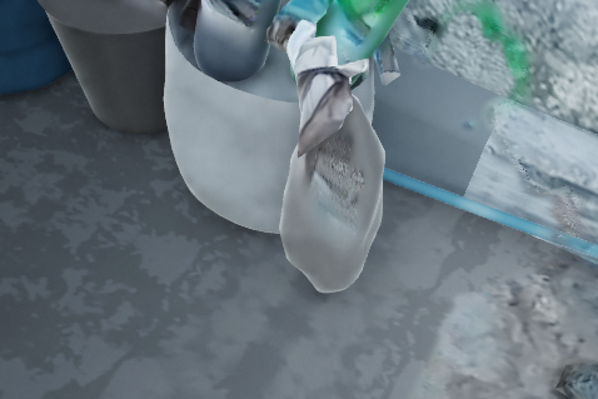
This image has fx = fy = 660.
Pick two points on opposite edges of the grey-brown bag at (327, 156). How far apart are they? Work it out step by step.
Actual size ≈ 10.2 cm
Edge pixels: (291, 155), (385, 159)
Apparent size = √((385 - 291)² + (159 - 155)²) = 94 px
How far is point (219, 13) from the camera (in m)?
0.762
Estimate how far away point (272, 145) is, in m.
0.792
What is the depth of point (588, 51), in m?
0.864
